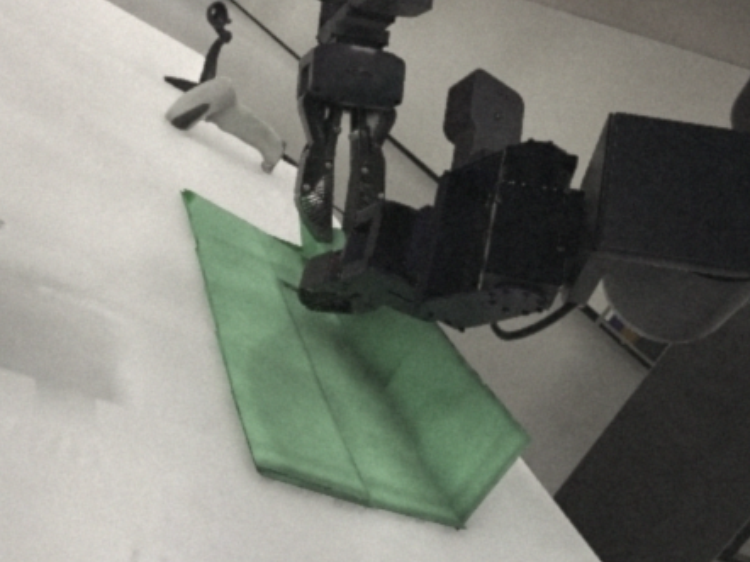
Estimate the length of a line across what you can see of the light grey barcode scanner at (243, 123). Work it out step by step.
Physical span: about 15.6 cm
Opposite edges: (183, 93), (286, 145)
Apparent span = sqrt((286 - 183)^2 + (145 - 93)^2) = 115 px
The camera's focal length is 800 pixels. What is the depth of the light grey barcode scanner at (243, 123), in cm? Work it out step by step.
Distance = focal length * physical span / apparent span = 800 * 15.6 / 115 = 108.5 cm
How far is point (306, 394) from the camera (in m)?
0.541
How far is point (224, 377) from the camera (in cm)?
51.7
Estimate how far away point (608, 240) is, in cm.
37.8
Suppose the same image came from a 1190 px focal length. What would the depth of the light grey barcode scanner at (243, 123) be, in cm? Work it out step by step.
Distance = focal length * physical span / apparent span = 1190 * 15.6 / 115 = 161.4 cm
